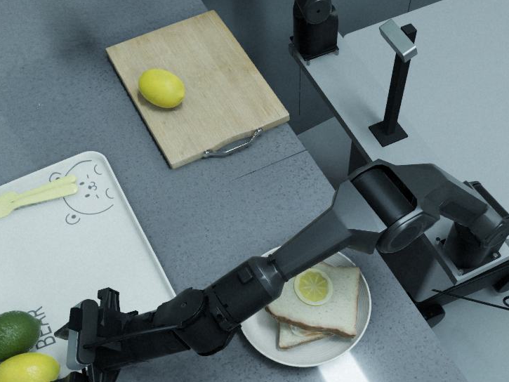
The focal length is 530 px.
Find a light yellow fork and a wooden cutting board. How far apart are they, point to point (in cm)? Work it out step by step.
Light yellow fork: at (5, 210), depth ≈ 86.8 cm
Wooden cutting board: at (201, 119), depth ≈ 94.7 cm
Difference across the image ≈ 35.0 cm
Depth difference = 94.7 - 86.8 = 7.9 cm
Distance = sqrt(difference across the image^2 + depth difference^2) = sqrt(35.0^2 + 7.9^2) = 35.9 cm
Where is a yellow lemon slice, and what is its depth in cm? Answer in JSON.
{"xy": [313, 286], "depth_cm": 74.8}
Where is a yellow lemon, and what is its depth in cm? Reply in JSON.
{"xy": [43, 366], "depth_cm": 70.4}
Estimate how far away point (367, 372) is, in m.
0.75
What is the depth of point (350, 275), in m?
0.77
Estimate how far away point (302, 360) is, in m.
0.75
